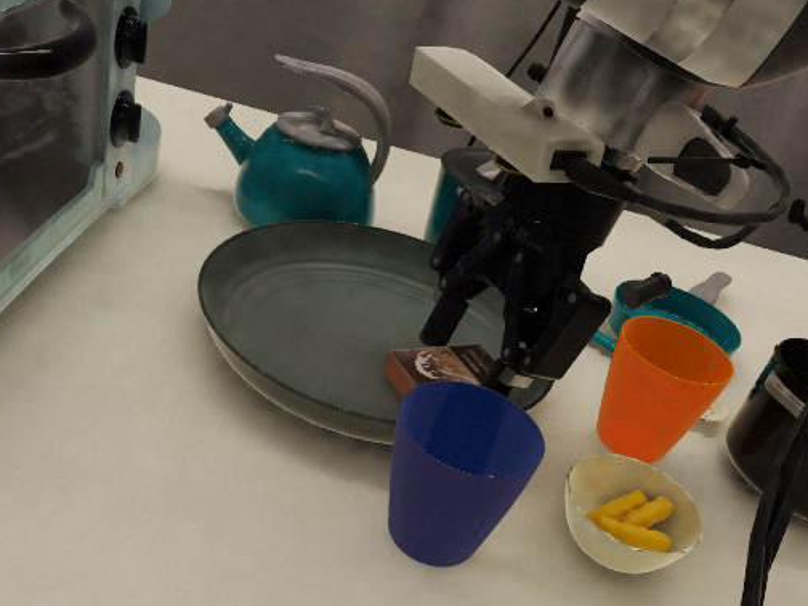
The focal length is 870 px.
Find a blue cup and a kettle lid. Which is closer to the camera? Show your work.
Blue cup: pixel (499, 435), depth: about 48.1 cm
Kettle lid: pixel (326, 127), depth: about 69.9 cm
Depths: 48.1 < 69.9
Answer: blue cup
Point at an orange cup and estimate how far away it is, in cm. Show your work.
Position in the image: (666, 390)
Endpoints: (607, 375), (708, 408)
Span in pixels = sqrt((708 - 607)^2 + (408 - 375)^2) = 106 px
Real span: about 6.8 cm
Distance from the camera = focal length * real span / span in pixels = 870 * 6.8 / 106 = 55.8 cm
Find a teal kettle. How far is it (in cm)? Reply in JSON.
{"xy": [323, 185], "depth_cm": 69.5}
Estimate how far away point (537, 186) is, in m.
0.49
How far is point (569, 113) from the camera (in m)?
0.47
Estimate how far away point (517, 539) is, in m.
0.51
